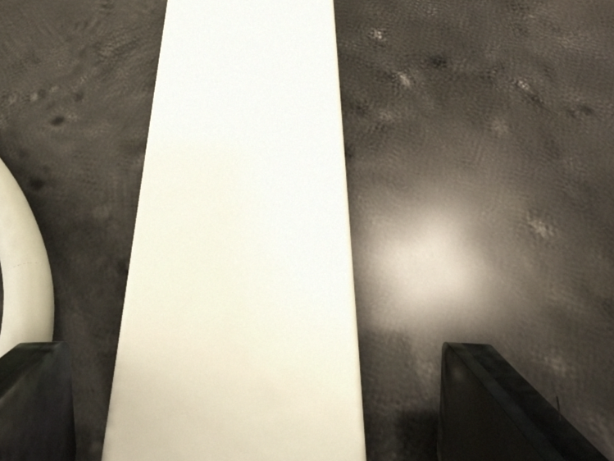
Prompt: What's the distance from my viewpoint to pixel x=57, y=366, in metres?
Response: About 0.068 m from the camera.

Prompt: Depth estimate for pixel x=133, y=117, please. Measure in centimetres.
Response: 12.6 cm from the camera.

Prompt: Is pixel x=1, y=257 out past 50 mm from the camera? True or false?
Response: true

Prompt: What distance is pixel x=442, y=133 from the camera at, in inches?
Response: It's 4.7 in away.

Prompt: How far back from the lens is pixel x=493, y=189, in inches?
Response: Roughly 4.4 in from the viewpoint.

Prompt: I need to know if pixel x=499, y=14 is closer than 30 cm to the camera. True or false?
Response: true

